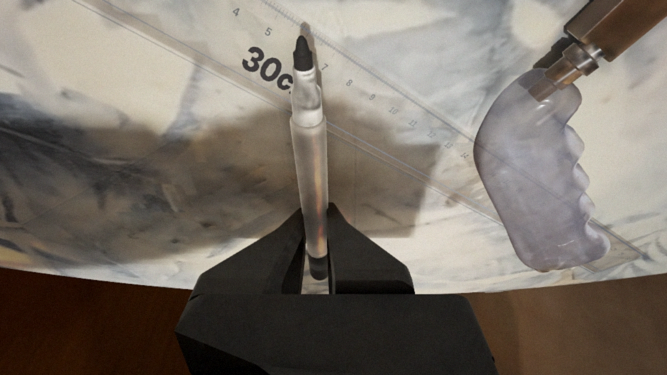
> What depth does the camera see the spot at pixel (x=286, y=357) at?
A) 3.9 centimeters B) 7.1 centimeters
B
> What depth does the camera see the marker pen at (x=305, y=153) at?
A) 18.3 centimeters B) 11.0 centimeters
B
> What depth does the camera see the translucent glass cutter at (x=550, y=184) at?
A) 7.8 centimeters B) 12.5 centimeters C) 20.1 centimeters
B
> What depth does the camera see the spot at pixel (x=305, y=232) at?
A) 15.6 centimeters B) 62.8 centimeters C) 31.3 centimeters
A
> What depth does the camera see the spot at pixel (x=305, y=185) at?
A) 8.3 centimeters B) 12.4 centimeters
B
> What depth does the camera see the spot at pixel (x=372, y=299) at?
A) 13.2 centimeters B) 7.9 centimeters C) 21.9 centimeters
B
